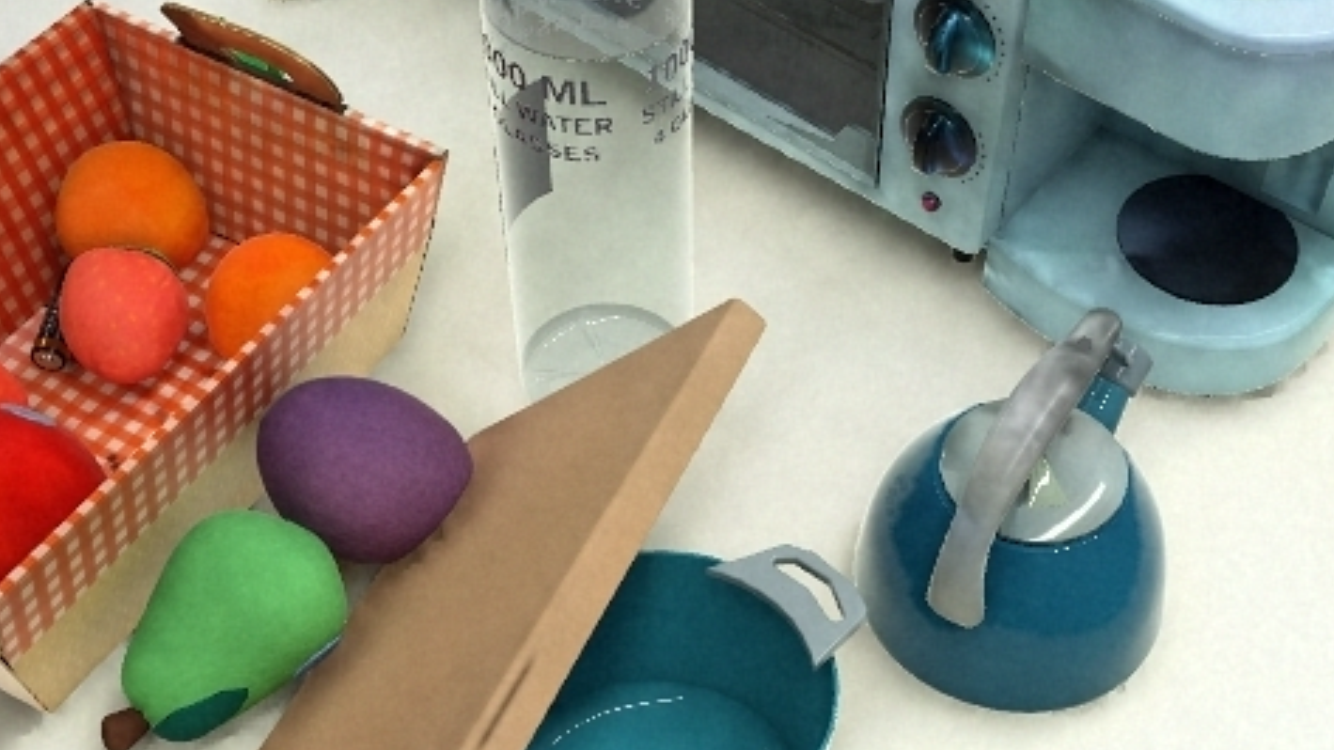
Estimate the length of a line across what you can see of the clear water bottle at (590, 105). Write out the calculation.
Actual size ≈ 7.1 cm
Endpoints: (490, 110), (690, 102)
Size in the image = √((690 − 490)² + (110 − 102)²) = 200 px
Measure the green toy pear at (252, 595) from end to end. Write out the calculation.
Actual size ≈ 8.4 cm
Endpoints: (121, 680), (326, 549)
Size in the image = √((326 − 121)² + (680 − 549)²) = 243 px
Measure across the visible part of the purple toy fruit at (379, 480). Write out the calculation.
Actual size ≈ 7.6 cm
Endpoints: (275, 400), (439, 525)
Size in the image = √((439 − 275)² + (525 − 400)²) = 206 px
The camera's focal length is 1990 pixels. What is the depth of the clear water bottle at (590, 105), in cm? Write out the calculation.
Depth = focal length × actual size / size in the image = 1990 × 7.1 / 200 = 70.6 cm
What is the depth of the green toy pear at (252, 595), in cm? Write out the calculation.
Depth = focal length × actual size / size in the image = 1990 × 8.4 / 243 = 68.8 cm
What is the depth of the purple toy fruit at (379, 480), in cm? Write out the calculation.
Depth = focal length × actual size / size in the image = 1990 × 7.6 / 206 = 73.4 cm
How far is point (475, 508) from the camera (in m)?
0.741
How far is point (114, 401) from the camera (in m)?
0.806
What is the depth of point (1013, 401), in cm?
69.5
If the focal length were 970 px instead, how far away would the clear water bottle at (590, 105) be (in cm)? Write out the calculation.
Depth = focal length × actual size / size in the image = 970 × 7.1 / 200 = 34.4 cm
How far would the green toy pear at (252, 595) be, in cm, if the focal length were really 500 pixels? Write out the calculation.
Depth = focal length × actual size / size in the image = 500 × 8.4 / 243 = 17.3 cm
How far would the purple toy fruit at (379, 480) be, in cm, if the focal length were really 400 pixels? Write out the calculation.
Depth = focal length × actual size / size in the image = 400 × 7.6 / 206 = 14.8 cm
